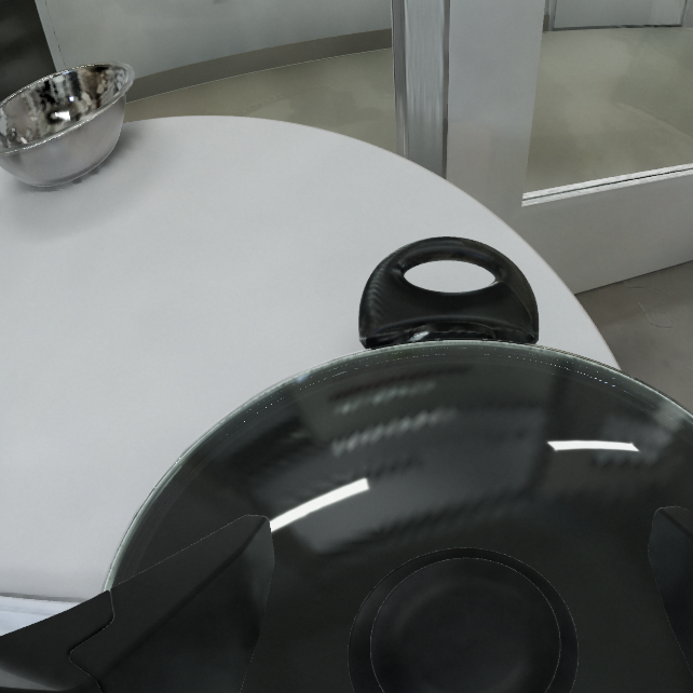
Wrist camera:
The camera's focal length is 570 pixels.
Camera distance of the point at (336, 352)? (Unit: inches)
Approx. 14.8 inches
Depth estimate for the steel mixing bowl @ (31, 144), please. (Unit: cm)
Approx. 46.1 centimetres
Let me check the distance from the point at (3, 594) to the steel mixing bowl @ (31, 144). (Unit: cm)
Approx. 38.8 centimetres
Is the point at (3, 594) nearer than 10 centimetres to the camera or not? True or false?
False
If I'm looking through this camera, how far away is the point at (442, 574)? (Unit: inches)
Approx. 5.0 inches
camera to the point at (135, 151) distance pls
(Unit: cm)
Approx. 57.5 centimetres
